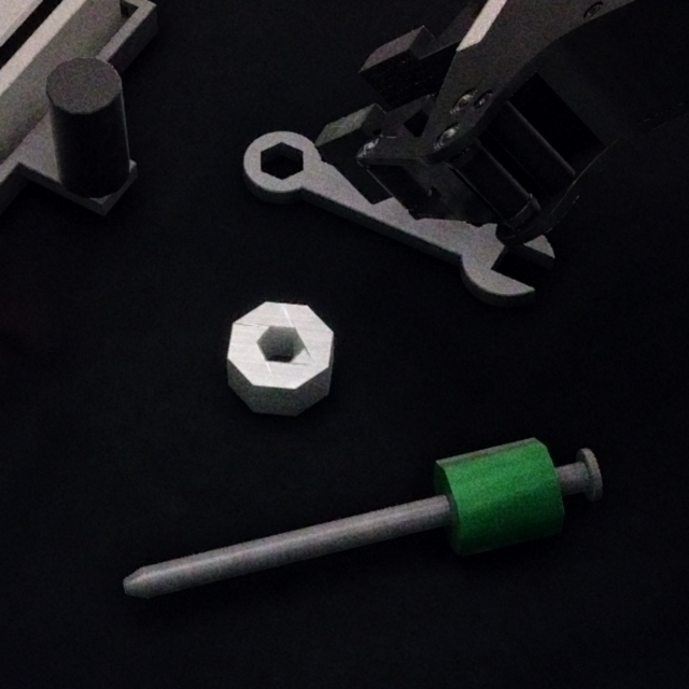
**Question:** Camera distance of the spacer at (266, 341)? I need it in millimetres.
**Answer:** 489

**Question:** In three-dimensional space, how far apart are the rod at (481, 490) and the spacer at (266, 341)? I need it in millimetres.
**Answer:** 63

**Question:** does the rod at (481, 490) exceed 750 millimeters in distance from the camera
Answer yes or no.
**Answer:** No

**Question:** how much behind the spot at (368, 162) is the spot at (45, 191)
I need it in millimetres.
**Answer:** 75

**Question:** the depth at the spot at (418, 447)? I need it in millimetres.
**Answer:** 485

**Question:** Give me the direct distance from the spot at (403, 361) to the spot at (418, 447). I need it in millimetres.
**Answer:** 22

